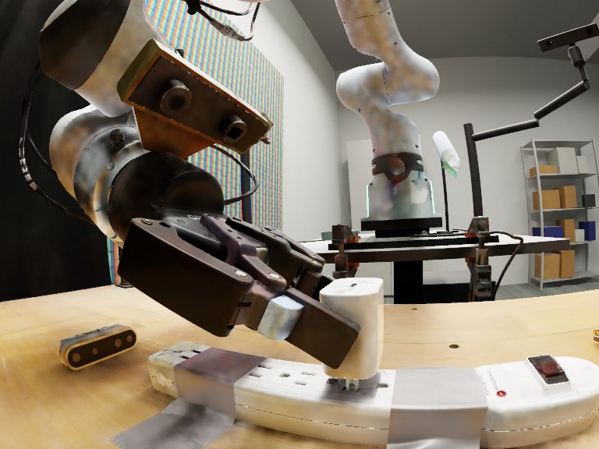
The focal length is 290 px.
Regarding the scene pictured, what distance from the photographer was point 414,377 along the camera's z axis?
13.7 centimetres

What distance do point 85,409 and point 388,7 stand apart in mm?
717

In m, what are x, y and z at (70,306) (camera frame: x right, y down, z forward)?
(-0.377, 0.136, 0.363)

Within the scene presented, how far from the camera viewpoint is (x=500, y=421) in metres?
0.089

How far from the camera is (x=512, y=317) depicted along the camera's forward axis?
25.8 cm

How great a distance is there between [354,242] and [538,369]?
1.272ft

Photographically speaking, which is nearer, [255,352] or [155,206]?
[155,206]

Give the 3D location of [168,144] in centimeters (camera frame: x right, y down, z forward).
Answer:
(-9.5, -5.8, 19.1)

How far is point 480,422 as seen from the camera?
0.311 ft

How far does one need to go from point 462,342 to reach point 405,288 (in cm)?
42.8

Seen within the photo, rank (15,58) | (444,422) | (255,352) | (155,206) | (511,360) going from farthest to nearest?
(15,58) > (255,352) > (511,360) > (155,206) > (444,422)

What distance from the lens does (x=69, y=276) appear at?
1.654ft

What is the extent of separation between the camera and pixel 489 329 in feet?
0.793

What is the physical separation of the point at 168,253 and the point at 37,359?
0.236 metres

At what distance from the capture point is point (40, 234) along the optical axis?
44.4 centimetres

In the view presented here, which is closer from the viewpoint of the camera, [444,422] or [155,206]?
[444,422]

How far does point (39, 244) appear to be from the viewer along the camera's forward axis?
1.444 ft
